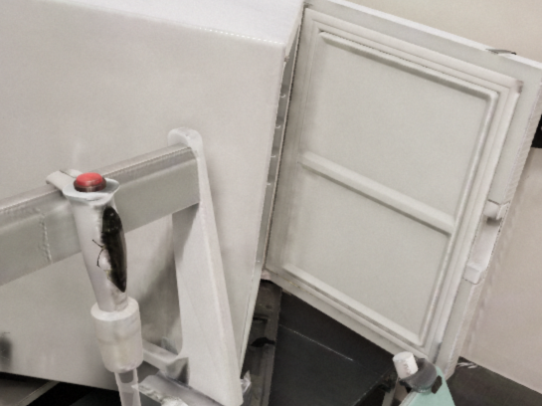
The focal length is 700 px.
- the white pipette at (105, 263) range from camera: 532 mm
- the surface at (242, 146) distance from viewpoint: 691 mm
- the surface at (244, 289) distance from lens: 756 mm
